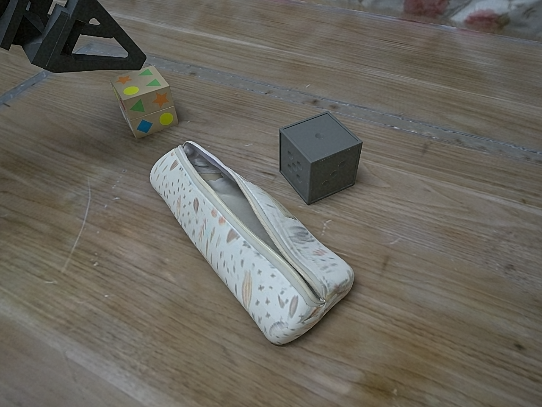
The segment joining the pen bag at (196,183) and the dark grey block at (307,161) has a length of 9 cm.
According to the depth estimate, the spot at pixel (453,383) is 25 cm from the camera.
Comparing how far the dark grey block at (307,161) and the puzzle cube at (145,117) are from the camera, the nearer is the dark grey block.
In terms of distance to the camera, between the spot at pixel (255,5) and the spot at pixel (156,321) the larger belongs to the spot at pixel (255,5).
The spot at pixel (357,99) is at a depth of 47 cm.
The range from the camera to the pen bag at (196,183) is 32 cm.
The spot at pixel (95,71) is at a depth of 53 cm.
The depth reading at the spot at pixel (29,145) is 43 cm.
